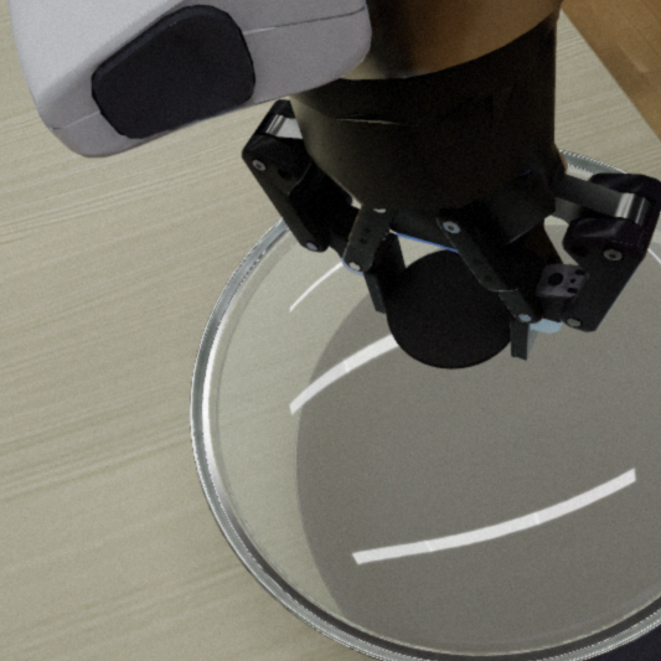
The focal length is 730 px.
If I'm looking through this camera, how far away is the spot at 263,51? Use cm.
13.9 centimetres
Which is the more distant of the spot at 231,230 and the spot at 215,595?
The spot at 231,230
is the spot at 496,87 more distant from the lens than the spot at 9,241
Nope
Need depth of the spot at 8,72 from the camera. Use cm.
70.6 centimetres
